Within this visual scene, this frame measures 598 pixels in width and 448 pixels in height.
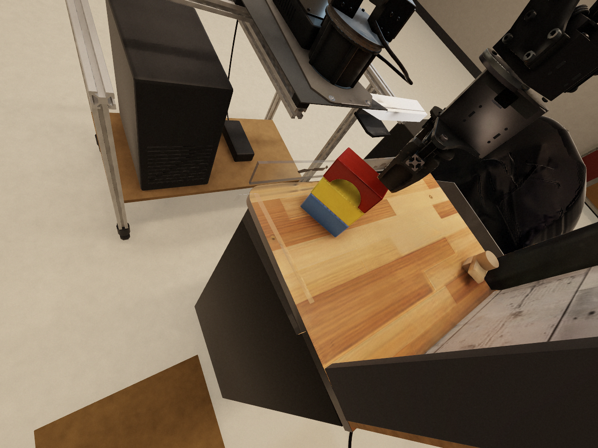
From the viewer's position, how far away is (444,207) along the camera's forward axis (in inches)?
18.71

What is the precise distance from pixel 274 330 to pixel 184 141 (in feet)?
1.401

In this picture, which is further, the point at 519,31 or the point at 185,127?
the point at 185,127

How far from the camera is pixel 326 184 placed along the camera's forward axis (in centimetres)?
27.8

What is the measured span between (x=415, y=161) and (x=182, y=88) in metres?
0.411

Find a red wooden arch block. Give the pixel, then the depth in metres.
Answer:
[363, 180], 0.253 metres

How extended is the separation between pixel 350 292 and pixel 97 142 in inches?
33.37

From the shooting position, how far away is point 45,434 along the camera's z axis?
0.487 meters

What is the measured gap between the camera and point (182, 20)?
1.667 feet

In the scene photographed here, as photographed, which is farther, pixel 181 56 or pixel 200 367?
pixel 200 367

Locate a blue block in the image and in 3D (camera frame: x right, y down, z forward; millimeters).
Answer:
(310,207), at (14, -19, 310)

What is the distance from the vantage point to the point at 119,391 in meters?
0.559

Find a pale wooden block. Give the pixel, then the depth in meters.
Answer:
[479, 271], 0.377 meters

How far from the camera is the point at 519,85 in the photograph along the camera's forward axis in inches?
6.53

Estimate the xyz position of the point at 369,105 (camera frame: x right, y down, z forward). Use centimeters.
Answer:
(11.2, -19.0, 41.2)

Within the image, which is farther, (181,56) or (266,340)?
(181,56)

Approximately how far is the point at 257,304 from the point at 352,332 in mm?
132

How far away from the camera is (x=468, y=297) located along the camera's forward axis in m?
0.380

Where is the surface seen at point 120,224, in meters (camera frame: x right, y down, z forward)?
(-0.433, 0.001, 0.628)

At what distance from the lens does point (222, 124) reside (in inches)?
21.21
